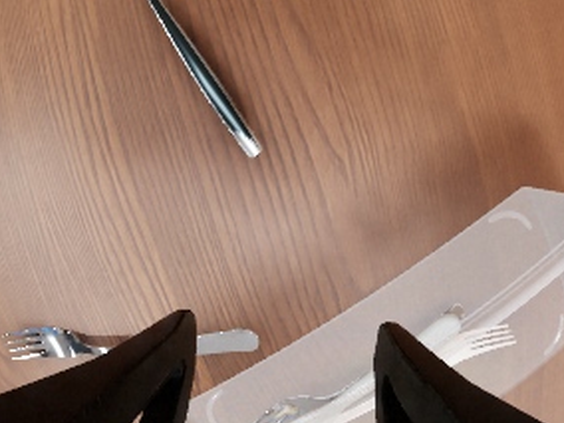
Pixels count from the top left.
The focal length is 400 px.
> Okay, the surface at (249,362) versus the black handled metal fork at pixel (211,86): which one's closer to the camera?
The black handled metal fork at pixel (211,86), by the look of it.
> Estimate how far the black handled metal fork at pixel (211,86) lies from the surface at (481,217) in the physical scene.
They're about 18.3 cm apart.
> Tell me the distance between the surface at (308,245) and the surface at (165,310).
My estimate is 10.0 cm.
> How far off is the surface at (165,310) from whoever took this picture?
I'd say 24.0 cm.
